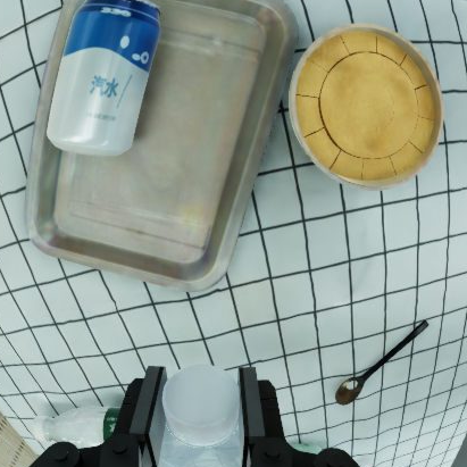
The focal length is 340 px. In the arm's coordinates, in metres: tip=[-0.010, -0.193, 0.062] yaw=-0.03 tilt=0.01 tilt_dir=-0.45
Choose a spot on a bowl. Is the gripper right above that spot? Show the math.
Bowl: pixel (403, 42)
Going straight down, the gripper lands at: (202, 380)
Gap right in the picture ≈ 0.133 m
Gap up in the picture ≈ 0.167 m
Picture right, in the arm's axes = (cos(yaw), sin(yaw)) = (cos(-0.03), sin(-0.03)) = (1.000, -0.030)
Picture up, in the arm's axes = (-sin(yaw), cos(yaw)) = (0.030, 1.000)
Move = gap right × picture right + gap up × picture up = 0.133 × (1.000, -0.030) + 0.167 × (0.030, 1.000) = (0.138, 0.163) m
Goal = tip + move = (-0.010, -0.193) + (0.138, 0.163) = (0.128, -0.030) m
Distance to move = √(0.138² + 0.163²) = 0.214 m
Lined up (within 0.02 m)? 0.214 ≥ 0.02, so no
